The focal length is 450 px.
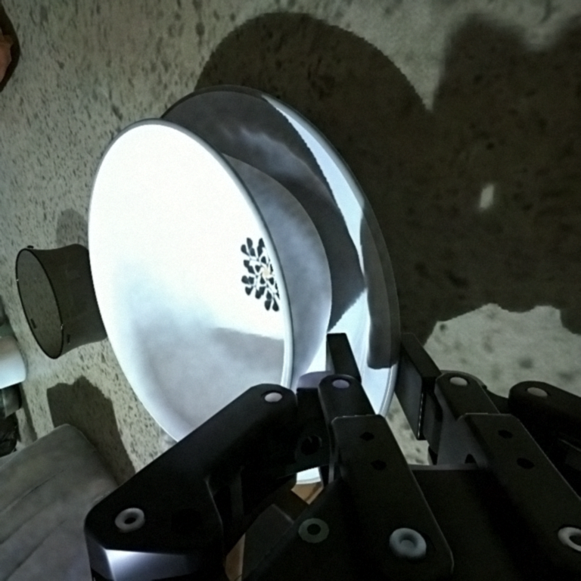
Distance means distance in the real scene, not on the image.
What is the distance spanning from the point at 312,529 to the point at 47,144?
452mm

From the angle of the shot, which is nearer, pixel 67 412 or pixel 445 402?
pixel 445 402

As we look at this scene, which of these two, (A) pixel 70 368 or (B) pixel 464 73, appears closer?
(B) pixel 464 73

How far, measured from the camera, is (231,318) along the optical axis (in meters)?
0.259

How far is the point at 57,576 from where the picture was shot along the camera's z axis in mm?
421

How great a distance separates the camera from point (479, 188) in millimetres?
162

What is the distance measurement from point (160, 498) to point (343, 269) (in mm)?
144

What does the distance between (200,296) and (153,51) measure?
155mm

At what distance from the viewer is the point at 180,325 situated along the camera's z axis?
0.843 ft

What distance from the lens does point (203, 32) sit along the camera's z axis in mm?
241

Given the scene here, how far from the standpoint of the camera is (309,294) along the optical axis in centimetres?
16.7

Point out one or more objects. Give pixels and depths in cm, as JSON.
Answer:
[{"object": "white bowl", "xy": [204, 296], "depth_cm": 26.3}]

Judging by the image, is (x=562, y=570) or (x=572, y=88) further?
(x=572, y=88)

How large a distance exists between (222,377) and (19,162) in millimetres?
400

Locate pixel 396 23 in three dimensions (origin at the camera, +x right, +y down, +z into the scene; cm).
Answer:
(4.0, -10.1, 16.9)

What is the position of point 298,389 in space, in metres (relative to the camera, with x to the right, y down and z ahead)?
(0.002, 0.029, 0.130)

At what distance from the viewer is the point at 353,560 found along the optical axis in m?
0.071

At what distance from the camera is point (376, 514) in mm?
71
